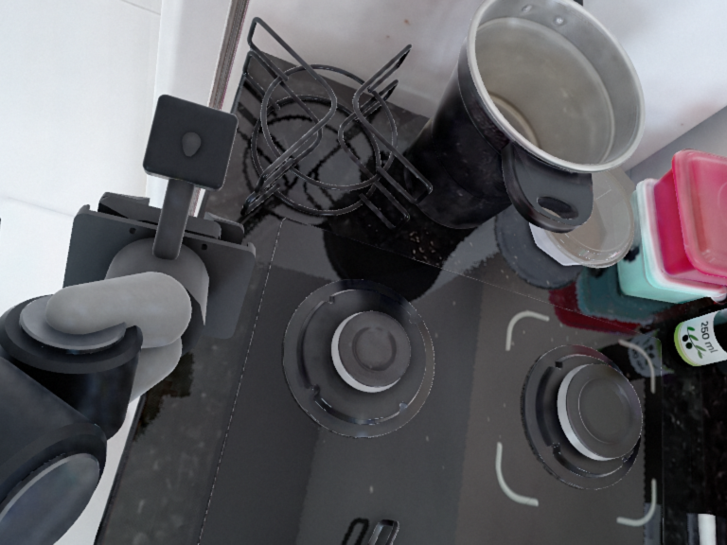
Which is the far one, the black metal grate at (261,185) or the burner cap at (608,399)? Return JSON.
=> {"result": "burner cap"}
Which would the camera see as farther away: pixel (564,100) or pixel (221,176)? Return JSON.
=> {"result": "pixel (564,100)"}
Tell me the distance from the camera to pixel (545,51). Use meters. Return JSON.
=> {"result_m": 0.583}
Camera-to-pixel (122,388) range? Use meters. Return JSON.
=> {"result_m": 0.285}
Does the camera see pixel (190,45) at a greater distance than pixel (150,243)? Return JSON.
=> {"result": true}
Work out how far pixel (242,139) is from the camera's viewpoint. Use meters. Return JSON.
=> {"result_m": 0.611}
Calculate the distance from the black metal grate at (261,185) to the burner cap at (608,399). Use meters. Return JSON.
=> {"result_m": 0.390}
